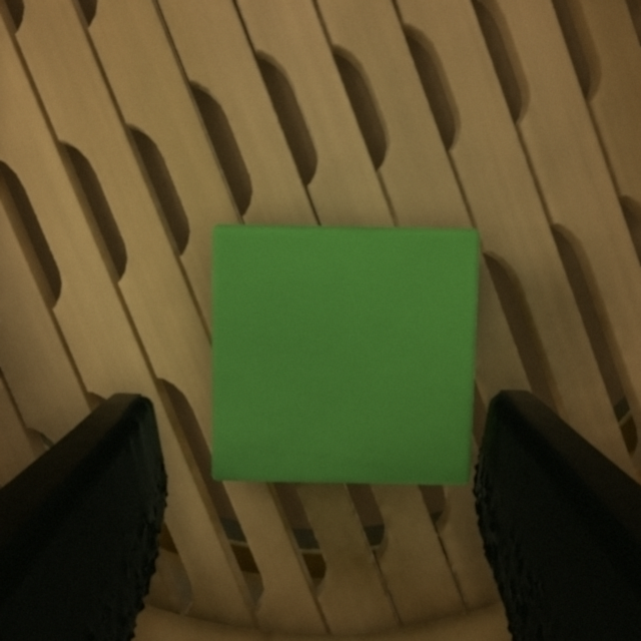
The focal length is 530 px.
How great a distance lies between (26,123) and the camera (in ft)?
0.321

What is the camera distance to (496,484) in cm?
7.4

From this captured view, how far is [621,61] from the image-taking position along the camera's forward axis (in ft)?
0.316

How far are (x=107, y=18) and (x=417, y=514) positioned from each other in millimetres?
109

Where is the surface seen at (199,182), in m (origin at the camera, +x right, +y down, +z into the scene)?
(-0.022, -0.025, 0.098)

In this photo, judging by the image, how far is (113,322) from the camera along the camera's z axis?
101 millimetres

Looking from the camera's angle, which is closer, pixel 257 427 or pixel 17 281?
pixel 257 427

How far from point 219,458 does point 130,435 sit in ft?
0.038

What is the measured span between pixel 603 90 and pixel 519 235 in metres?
0.030

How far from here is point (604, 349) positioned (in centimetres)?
10.5

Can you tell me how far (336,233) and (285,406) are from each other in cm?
2.2

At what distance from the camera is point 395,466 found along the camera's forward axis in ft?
0.222

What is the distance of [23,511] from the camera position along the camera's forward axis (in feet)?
0.170

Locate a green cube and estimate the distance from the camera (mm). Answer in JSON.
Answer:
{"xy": [371, 394], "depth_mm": 67}

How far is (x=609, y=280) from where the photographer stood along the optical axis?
100 mm

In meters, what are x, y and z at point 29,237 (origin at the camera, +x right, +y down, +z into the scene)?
(-0.057, -0.016, 0.104)
